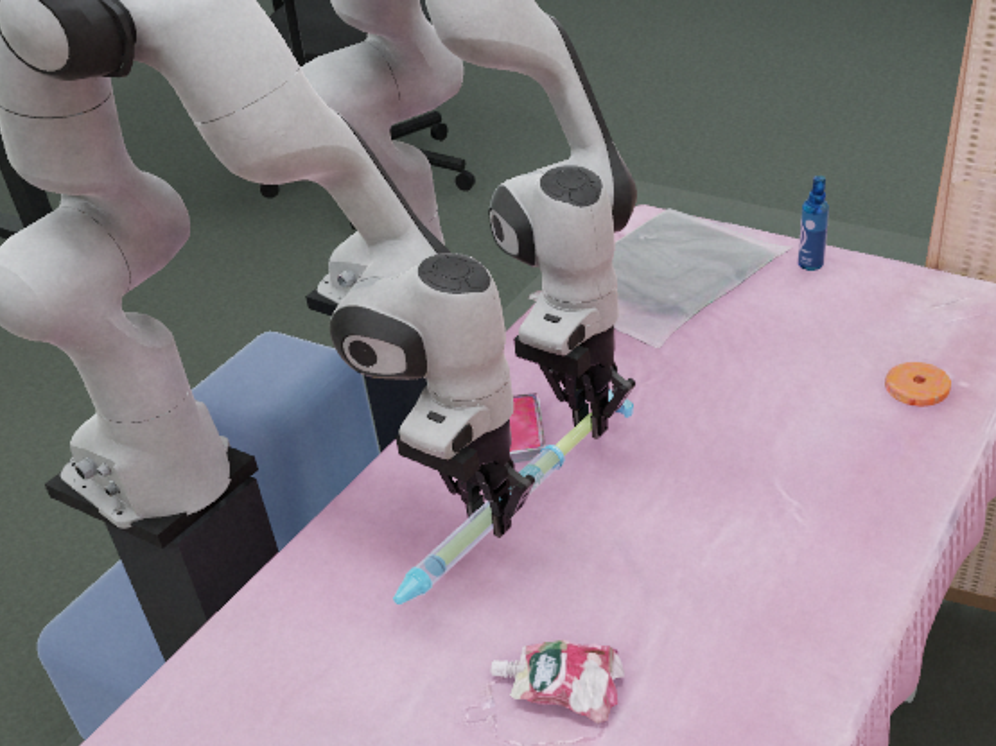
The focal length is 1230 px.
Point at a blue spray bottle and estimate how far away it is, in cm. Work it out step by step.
Pixel: (815, 228)
Edge pixels: (810, 270), (816, 195)
Size in pixels = √((816 - 810)² + (270 - 195)²) = 75 px
Actual size ≈ 12.0 cm
Distance = focal length · actual size / size in pixels = 1230 · 12.0 / 75 = 196.8 cm
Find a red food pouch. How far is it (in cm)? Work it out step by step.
Pixel: (541, 682)
Edge pixels: (520, 660), (615, 688)
Size in pixels = √((615 - 520)² + (688 - 660)²) = 99 px
Actual size ≈ 11.2 cm
Distance = focal length · actual size / size in pixels = 1230 · 11.2 / 99 = 139.2 cm
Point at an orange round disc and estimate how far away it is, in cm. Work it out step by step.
Pixel: (903, 377)
Edge pixels: (884, 384), (951, 384)
Size in pixels = 951 - 884 = 67 px
Actual size ≈ 9.0 cm
Distance = focal length · actual size / size in pixels = 1230 · 9.0 / 67 = 165.2 cm
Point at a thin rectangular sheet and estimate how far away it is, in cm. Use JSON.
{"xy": [682, 251], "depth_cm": 194.9}
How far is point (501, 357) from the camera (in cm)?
126.8
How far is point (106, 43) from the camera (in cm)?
104.5
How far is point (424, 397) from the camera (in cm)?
129.0
